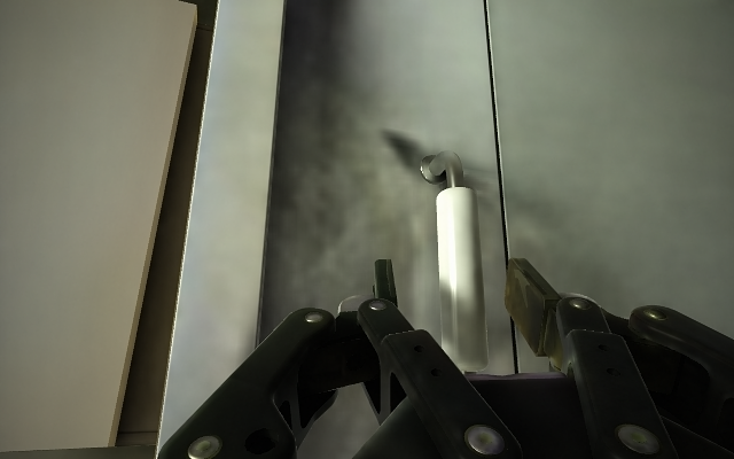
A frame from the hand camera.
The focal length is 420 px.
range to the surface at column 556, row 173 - 9.6 in
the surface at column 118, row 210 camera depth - 11.7 in
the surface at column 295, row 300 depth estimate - 7.0 in
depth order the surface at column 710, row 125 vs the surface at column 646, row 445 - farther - the surface at column 710, row 125
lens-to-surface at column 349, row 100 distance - 8.4 in
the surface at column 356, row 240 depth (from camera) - 7.6 in
